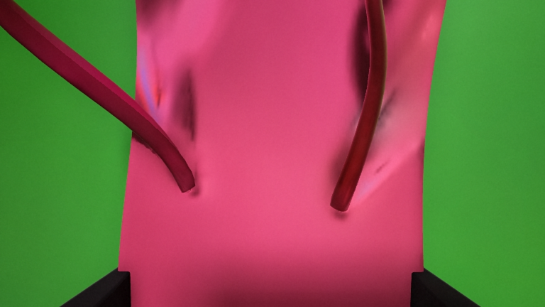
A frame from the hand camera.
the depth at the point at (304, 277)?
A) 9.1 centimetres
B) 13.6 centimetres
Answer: A)
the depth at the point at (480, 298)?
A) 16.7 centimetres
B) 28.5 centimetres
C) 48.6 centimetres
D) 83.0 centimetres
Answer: A)
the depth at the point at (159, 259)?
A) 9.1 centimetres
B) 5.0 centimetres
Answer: A)
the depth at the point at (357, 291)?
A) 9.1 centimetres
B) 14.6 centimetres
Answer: A)
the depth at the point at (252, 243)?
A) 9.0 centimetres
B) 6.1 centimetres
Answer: A)
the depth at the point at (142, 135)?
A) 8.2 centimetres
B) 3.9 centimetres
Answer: A)
